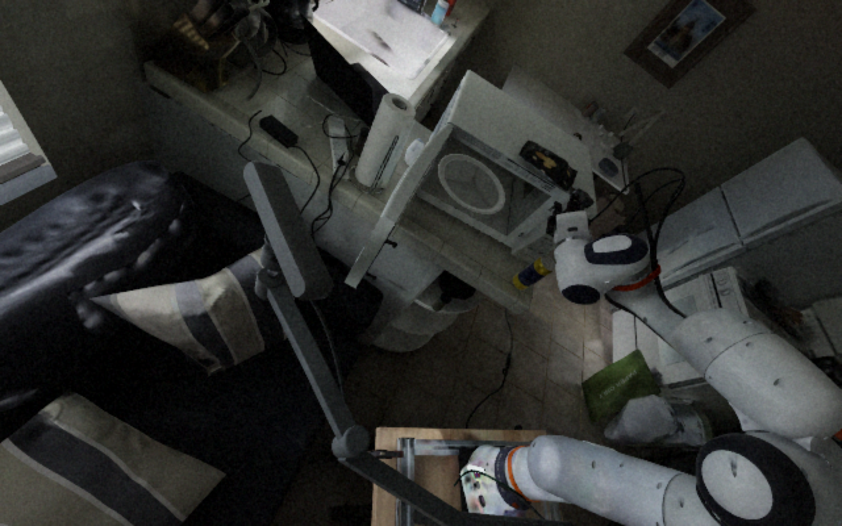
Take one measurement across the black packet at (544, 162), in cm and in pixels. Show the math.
True span ≈ 18.0 cm
Edges: (522, 148), (574, 181)
Span in the image = √((574 - 522)² + (181 - 148)²) = 62 px
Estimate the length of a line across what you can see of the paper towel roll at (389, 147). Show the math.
True span ≈ 10.6 cm
Edges: (367, 137), (401, 153)
Span in the image = √((401 - 367)² + (153 - 137)²) = 38 px
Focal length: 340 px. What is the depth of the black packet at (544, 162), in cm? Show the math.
Distance from the camera = focal length · true span / span in the image = 340 · 18.0 / 62 = 98.7 cm
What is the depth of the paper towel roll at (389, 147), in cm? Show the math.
Distance from the camera = focal length · true span / span in the image = 340 · 10.6 / 38 = 94.8 cm
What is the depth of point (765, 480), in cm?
37.0
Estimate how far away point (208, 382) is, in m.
1.06
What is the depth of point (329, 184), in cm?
103.4
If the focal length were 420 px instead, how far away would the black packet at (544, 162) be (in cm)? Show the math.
Distance from the camera = focal length · true span / span in the image = 420 · 18.0 / 62 = 121.9 cm
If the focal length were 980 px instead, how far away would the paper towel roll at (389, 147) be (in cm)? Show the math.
Distance from the camera = focal length · true span / span in the image = 980 · 10.6 / 38 = 273.4 cm
